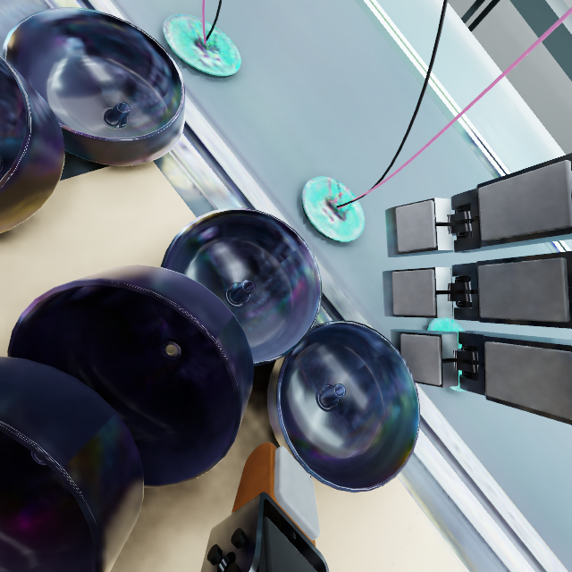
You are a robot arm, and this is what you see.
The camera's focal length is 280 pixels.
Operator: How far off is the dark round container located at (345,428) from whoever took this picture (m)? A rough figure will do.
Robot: 0.15
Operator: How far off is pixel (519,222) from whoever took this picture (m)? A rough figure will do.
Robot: 0.12
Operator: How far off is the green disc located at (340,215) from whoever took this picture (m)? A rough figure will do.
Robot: 0.22
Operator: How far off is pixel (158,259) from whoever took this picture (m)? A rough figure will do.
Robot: 0.15
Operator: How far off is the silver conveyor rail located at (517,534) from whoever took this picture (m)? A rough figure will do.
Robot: 0.19
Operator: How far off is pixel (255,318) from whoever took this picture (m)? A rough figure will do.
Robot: 0.15
